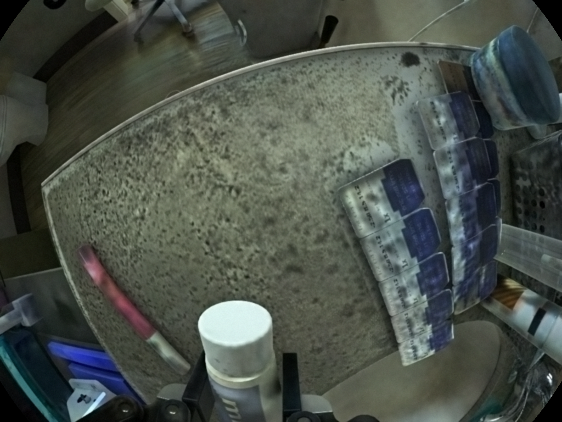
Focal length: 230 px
- How far from the camera would you say the long white cord at (415, 37) is? I need it in inches.
- 9.7 in.
- Along the viewing direction, how far away is the blue white pack at (377, 201)? I need it in inches.
- The depth is 4.3 in.
- Can you tell how far point (107, 316) is from the camera? I need it in inches.
- Maybe 5.3 in.
- Tell me whether the lip gloss at (154, 340) is closer to the camera than point (365, 378).
- Yes.
- Which lies at the greater depth: point (366, 11) or point (419, 256)?
- Point (366, 11) is more distant.
- Using depth, how far is point (107, 316) from the long white cord at (415, 37)? I need it in inches.
- 20.8 in
- Checking: how far is the small blue container at (509, 109) from my camera right now? I need it in inches.
- Close to 3.5 in.
